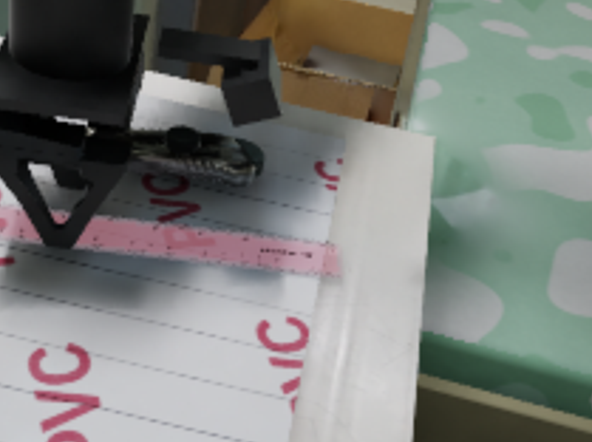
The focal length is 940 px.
distance camera pixel [26, 80]
[inches]
16.6
Could you estimate how far pixel [346, 72] is from the camera (inches)?
78.6
How far does pixel [29, 140] lie from the point of view of this shot (inches)?
16.6
